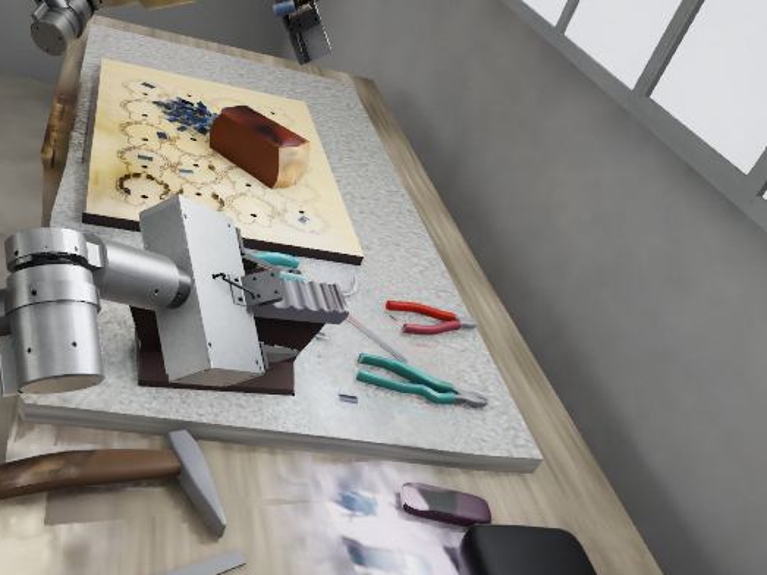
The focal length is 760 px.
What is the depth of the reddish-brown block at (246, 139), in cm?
127.2
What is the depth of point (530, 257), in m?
1.42
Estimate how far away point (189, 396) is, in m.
0.84
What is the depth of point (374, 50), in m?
2.39
